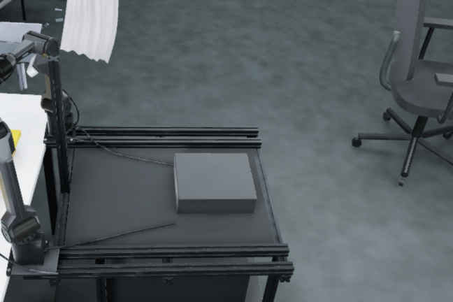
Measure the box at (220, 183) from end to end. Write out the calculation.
True span ≈ 26.7 cm
Endpoints: (174, 183), (253, 183)
Span in pixels = 253 − 174 = 79 px
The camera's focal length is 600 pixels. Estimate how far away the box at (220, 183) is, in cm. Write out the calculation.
Distance = focal length × true span ÷ span in pixels = 600 × 26.7 ÷ 79 = 202.8 cm
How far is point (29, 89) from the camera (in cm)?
373.2
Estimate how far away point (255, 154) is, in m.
2.261
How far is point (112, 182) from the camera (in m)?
2.093
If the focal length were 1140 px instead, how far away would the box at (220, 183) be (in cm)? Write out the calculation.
Distance = focal length × true span ÷ span in pixels = 1140 × 26.7 ÷ 79 = 385.3 cm
